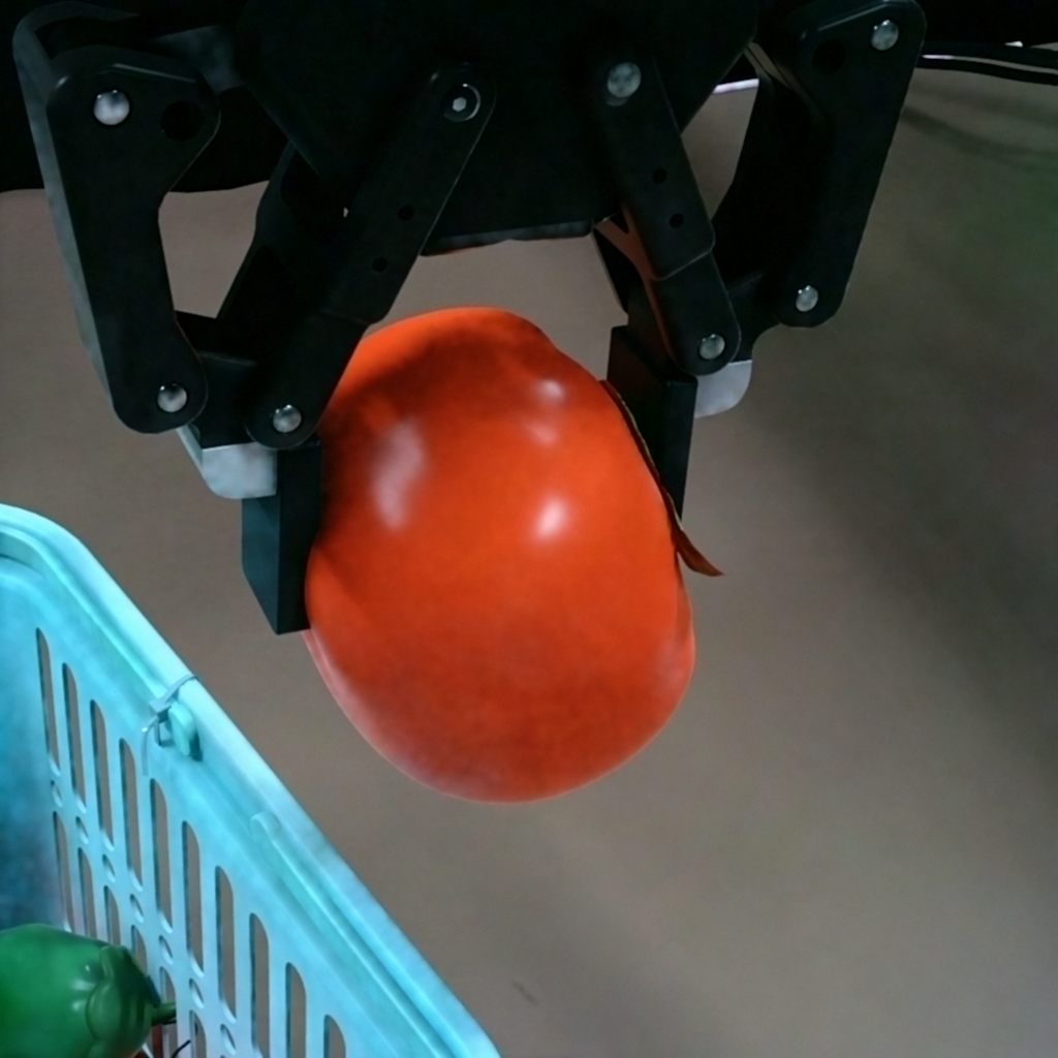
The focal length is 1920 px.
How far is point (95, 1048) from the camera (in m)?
0.483
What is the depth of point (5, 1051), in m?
0.479
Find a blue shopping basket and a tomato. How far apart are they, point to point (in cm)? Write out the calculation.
Blue shopping basket: at (374, 957), depth: about 38.2 cm
Tomato: at (484, 645), depth: about 31.0 cm
Offset in the image plane: about 7.0 cm
Depth offset = 38.2 - 31.0 = 7.2 cm
Total distance = sqrt(offset in the image plane^2 + depth offset^2) = sqrt(7.0^2 + 7.2^2) = 10.0 cm
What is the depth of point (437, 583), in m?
0.307
